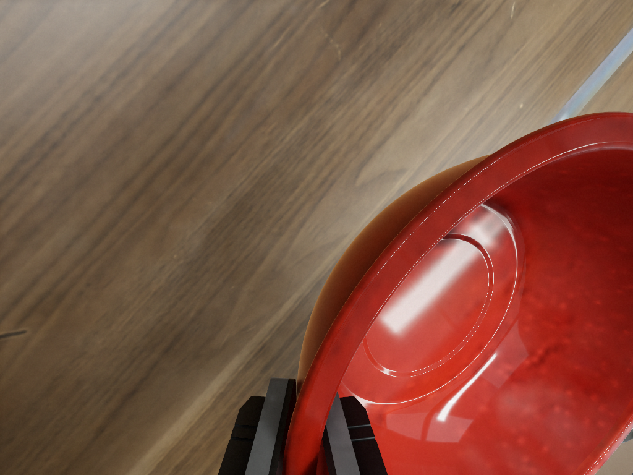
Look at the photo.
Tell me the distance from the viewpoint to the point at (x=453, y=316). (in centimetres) about 18.2 centimetres
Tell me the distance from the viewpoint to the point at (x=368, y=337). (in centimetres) about 16.5 centimetres
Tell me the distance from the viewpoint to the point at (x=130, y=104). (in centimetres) about 19.6 centimetres
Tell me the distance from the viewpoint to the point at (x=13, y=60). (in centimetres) about 17.2 centimetres
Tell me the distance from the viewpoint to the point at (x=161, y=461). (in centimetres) about 27.3 centimetres
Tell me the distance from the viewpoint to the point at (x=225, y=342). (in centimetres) about 26.4 centimetres
